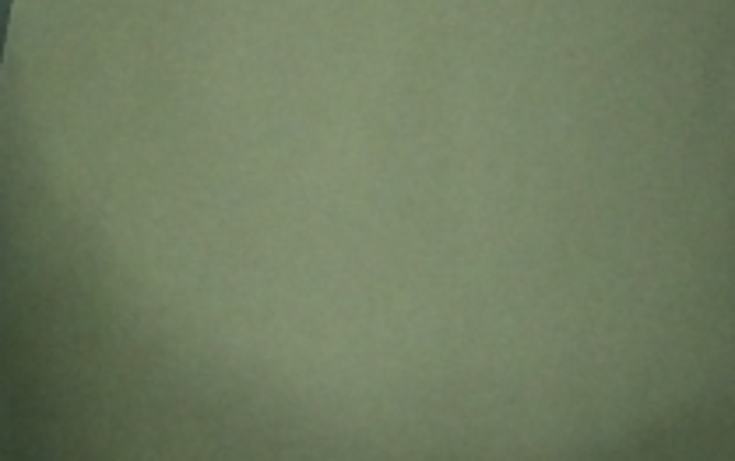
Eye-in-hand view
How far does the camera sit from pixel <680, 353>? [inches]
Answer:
5.7 in
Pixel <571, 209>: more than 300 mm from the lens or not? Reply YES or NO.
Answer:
NO
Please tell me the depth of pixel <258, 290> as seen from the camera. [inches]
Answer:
5.5 in
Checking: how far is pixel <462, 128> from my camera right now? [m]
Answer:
0.136 m
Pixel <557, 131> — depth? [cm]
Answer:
13.8 cm
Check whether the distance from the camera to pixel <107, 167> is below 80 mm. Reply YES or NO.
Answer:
NO
